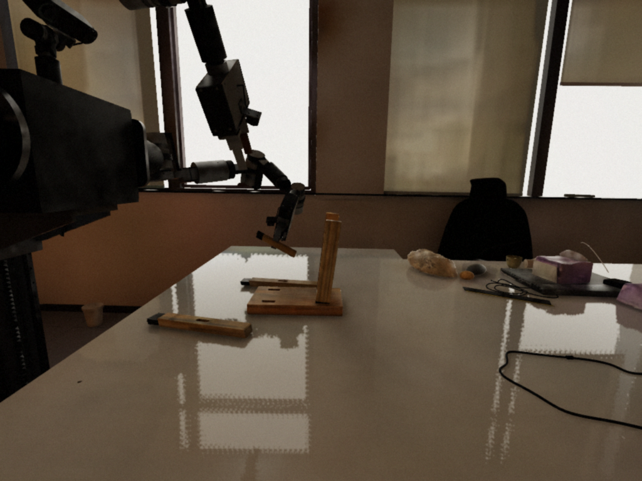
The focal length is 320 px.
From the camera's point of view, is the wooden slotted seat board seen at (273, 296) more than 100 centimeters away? No
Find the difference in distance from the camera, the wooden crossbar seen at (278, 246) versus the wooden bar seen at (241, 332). 32.1 centimeters
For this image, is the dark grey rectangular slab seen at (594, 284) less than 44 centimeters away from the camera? No
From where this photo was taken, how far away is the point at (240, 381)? 51.5 centimeters
